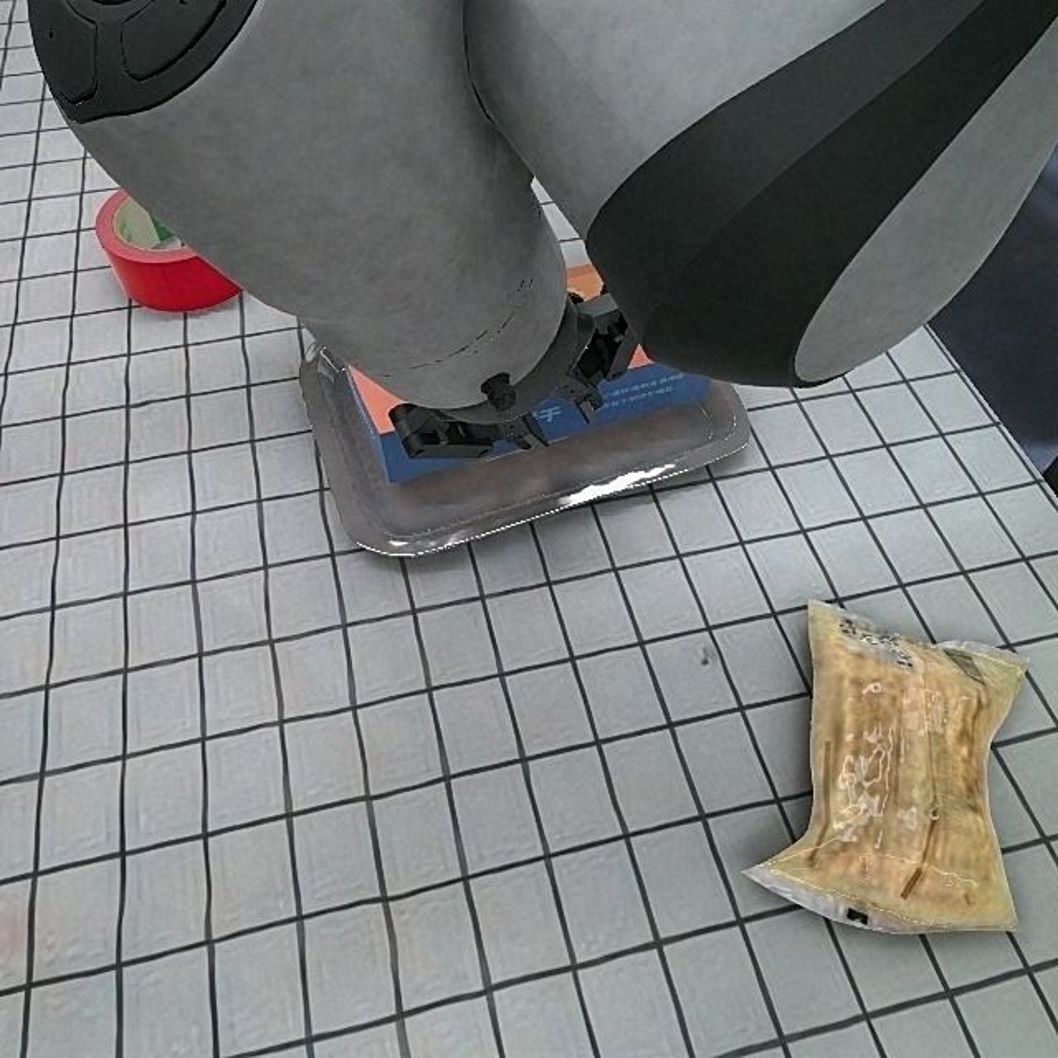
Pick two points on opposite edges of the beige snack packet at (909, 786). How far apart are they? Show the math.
Real size ≈ 14.8 cm
Opposite edges: (874, 930), (945, 641)
Size in the image = √((945 - 874)² + (930 - 641)²) = 298 px
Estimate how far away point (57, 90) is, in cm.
17.7
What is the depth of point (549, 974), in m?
0.38
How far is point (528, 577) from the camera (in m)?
0.49
